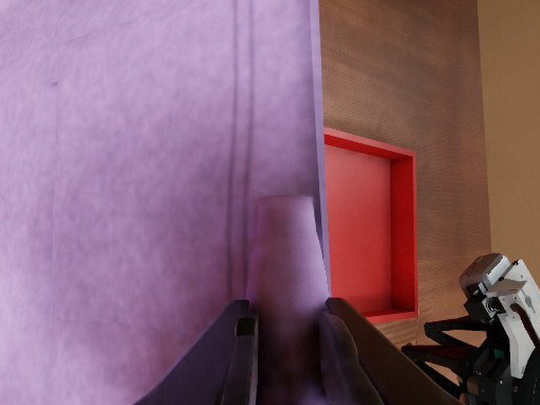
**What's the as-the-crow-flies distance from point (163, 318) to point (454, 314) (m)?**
approx 0.781 meters

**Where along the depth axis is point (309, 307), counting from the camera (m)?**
0.071 meters.

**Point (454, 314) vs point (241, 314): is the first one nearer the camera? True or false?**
false

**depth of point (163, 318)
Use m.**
I'd say 0.114 meters.

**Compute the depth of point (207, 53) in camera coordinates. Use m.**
0.119 meters from the camera.

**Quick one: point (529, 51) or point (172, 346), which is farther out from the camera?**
Point (529, 51) lies farther out.

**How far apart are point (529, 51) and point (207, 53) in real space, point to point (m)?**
~0.908 meters

